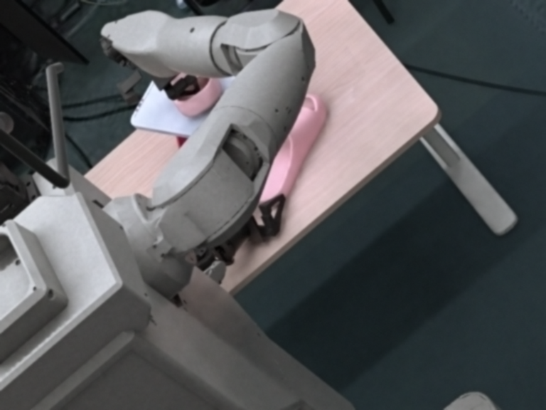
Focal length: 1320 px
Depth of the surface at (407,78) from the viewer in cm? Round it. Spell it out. Two hundred fifty-eight centimetres
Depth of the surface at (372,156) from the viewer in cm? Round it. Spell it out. Two hundred fifty-three centimetres
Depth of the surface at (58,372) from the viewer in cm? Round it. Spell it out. One hundred fifty-five centimetres
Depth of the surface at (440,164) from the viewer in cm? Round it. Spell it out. Three hundred twenty-one centimetres
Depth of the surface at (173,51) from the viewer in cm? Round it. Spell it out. Two hundred twenty-five centimetres
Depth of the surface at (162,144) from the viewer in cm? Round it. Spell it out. Two hundred ninety-two centimetres
